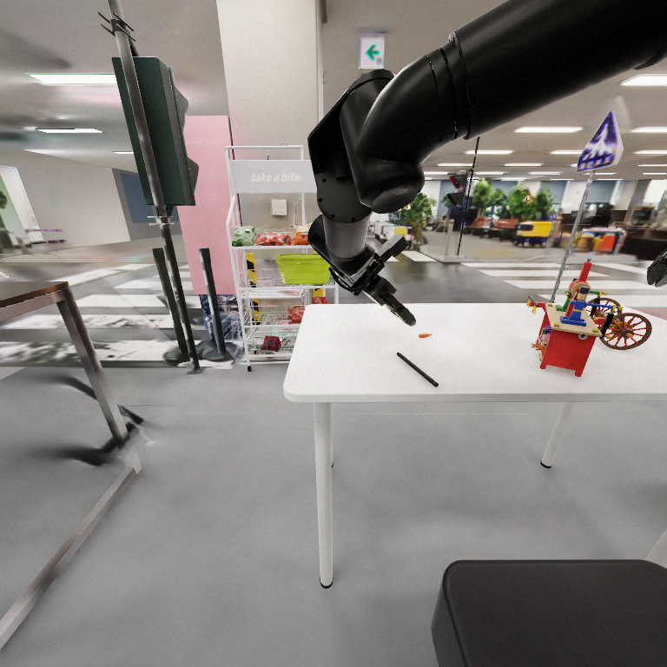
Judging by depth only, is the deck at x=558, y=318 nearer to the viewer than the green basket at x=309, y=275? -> Yes
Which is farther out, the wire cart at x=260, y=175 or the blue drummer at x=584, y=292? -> The wire cart
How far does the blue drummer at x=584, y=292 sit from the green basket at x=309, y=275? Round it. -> 160 cm
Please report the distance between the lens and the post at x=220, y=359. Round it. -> 232 cm
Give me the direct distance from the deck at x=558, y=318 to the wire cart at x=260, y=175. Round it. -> 193 cm
